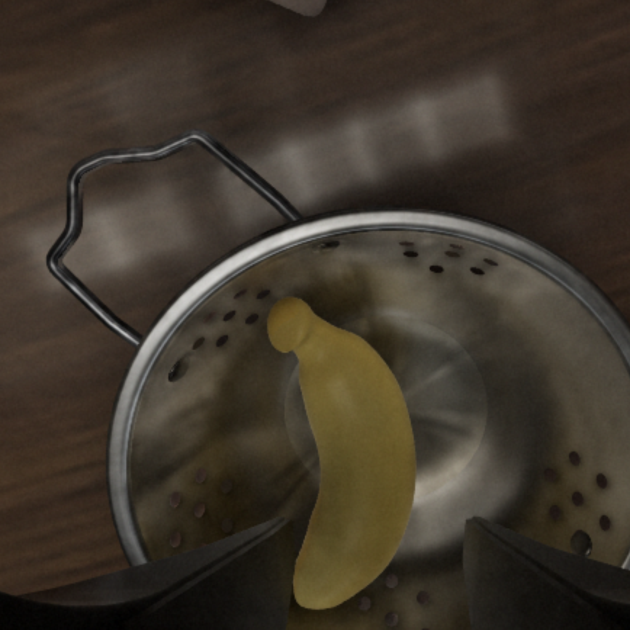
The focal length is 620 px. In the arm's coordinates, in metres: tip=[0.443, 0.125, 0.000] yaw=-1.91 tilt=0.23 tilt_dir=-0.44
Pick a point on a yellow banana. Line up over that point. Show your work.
Yellow banana: at (370, 459)
Going straight down, the gripper lands at: (378, 519)
Error right in the image ≈ -0.001 m
Error up in the image ≈ 0.012 m
Image right, in the arm's axes = (cos(yaw), sin(yaw)) = (cos(-1.91), sin(-1.91)) = (-0.333, -0.943)
Image up, in the arm's axes = (-sin(yaw), cos(yaw)) = (0.943, -0.333)
Move = error right × image right + error up × image up = -0.001 × (-0.333, -0.943) + 0.012 × (0.943, -0.333) = (0.012, -0.003) m
New position = tip + move = (0.443, 0.125) + (0.012, -0.003) = (0.455, 0.122) m
Length of the move = √(0.012² + (-0.003)²) = 0.012 m
Lined up to begin with (within 0.02 m)? 0.012 < 0.02, so yes
